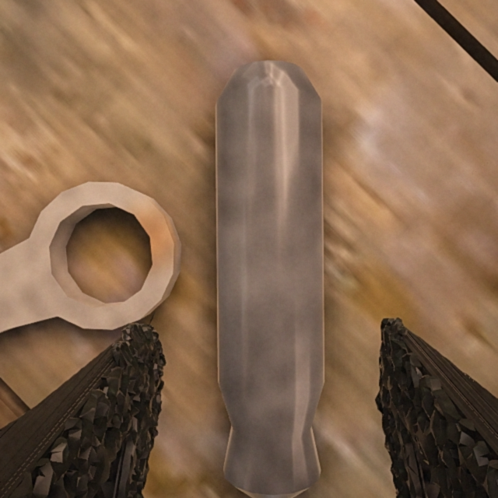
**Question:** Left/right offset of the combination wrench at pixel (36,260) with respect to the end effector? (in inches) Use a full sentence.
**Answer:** The lateral offset of the combination wrench at pixel (36,260) from the gripper fingertips is 2.1 in to the left.

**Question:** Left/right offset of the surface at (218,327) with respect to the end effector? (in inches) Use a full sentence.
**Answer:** The lateral offset of the surface at (218,327) from the gripper fingertips is 0.4 in to the left.

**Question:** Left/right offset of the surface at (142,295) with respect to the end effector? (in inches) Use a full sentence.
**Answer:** The lateral offset of the surface at (142,295) from the gripper fingertips is 1.1 in to the left.

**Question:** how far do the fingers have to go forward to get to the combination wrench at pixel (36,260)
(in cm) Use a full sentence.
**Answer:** The forward distance from the fingertips along the gripper's pointing direction to the combination wrench at pixel (36,260) is 1.8 cm.

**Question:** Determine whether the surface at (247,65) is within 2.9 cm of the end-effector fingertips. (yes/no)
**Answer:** no

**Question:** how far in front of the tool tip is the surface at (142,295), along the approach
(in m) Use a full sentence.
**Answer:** In the pointing direction, the distance still to close between the jaws and the surface at (142,295) is 0.014 m.

